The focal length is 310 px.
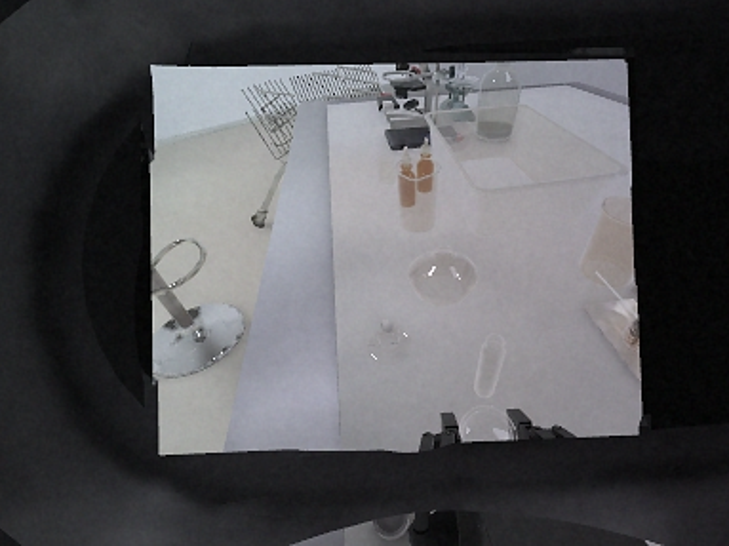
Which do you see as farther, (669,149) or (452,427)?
(452,427)

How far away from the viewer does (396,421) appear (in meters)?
0.286

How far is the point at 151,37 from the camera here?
0.017 metres

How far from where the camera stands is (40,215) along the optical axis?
18mm

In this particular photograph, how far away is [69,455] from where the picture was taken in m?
0.016

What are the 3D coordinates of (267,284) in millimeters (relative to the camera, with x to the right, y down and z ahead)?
(-127, 16, 465)

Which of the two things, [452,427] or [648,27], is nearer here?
[648,27]

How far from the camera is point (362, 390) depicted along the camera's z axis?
12.39 inches

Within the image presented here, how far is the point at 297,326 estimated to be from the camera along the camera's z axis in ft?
1.304

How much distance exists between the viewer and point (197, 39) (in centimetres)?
1.8

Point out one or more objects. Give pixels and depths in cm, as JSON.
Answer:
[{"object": "clear glass container", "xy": [453, 282], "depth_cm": 35.2}, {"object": "clear vial", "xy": [488, 381], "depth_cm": 26.4}, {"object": "stool", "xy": [208, 345], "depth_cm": 135.9}, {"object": "glass beaker", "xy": [421, 202], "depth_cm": 46.6}, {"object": "clear plastic tray", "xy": [490, 158], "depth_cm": 70.2}]

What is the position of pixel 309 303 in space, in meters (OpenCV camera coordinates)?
(-0.064, 0.040, 0.425)

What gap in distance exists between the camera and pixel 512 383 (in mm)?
292

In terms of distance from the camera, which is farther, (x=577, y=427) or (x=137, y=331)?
(x=577, y=427)

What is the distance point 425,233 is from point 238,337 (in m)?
1.123

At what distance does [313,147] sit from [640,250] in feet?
3.084

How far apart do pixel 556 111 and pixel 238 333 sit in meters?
1.468

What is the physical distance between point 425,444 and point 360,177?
618 millimetres
